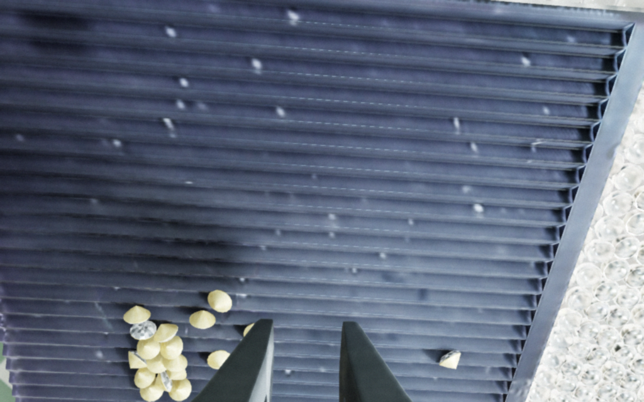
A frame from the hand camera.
The spot at 606,16 lies at roughly 0.105 m from the camera.
The distance between the lens and the spot at 349,370 is 0.091 m.
From the viewpoint of this photo, the spot at 484,145 is 0.120 m away.
The camera's distance to the pale yellow cone near 224,302 comes out to 0.135 m.
In this image, the depth of the spot at 560,313 is roughly 0.149 m.
Looking through the camera, the spot at 585,227 is about 0.128 m away.
